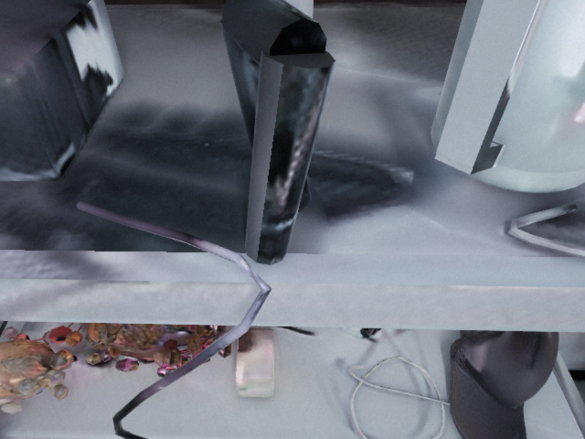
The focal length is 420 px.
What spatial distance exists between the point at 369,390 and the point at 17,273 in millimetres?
540

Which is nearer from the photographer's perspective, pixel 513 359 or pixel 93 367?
pixel 513 359

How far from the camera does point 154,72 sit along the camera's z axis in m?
0.53

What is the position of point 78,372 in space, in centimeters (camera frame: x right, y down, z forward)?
(-34.9, 24.9, 66.6)

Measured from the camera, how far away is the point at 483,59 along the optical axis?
25.9 cm

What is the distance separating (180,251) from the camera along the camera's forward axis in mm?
309

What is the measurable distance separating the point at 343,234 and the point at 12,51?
30.0 cm

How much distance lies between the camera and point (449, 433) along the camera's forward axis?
24.44 inches

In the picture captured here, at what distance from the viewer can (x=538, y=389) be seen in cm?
61.1

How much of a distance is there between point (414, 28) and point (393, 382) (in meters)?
0.54

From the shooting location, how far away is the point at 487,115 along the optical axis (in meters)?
0.27

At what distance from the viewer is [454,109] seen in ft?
0.94

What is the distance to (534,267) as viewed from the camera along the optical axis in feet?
0.99

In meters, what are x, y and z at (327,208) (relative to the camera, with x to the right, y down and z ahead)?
(0.029, -0.009, 0.345)

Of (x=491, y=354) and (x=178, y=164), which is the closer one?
(x=178, y=164)

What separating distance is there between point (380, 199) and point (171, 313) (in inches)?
7.55

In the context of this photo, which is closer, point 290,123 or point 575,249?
point 290,123
